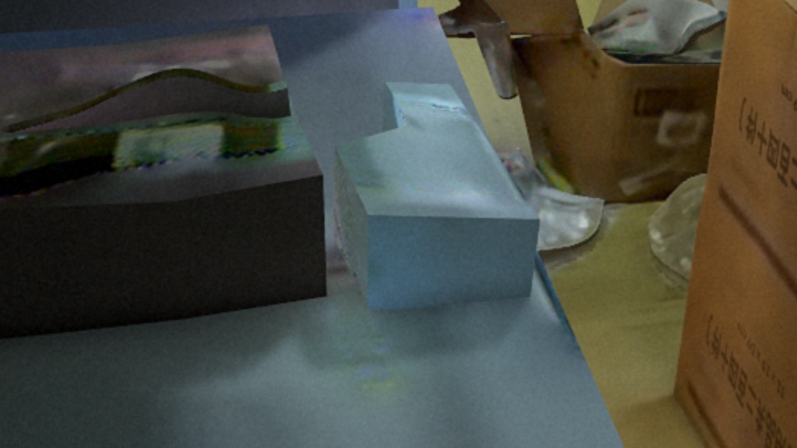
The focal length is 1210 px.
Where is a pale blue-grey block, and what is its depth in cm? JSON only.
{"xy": [465, 214], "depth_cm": 43.4}
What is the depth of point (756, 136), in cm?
119.4
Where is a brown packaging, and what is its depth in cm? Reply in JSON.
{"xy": [465, 19], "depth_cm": 167.4}
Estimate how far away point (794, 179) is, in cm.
113.5
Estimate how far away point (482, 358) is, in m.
0.43
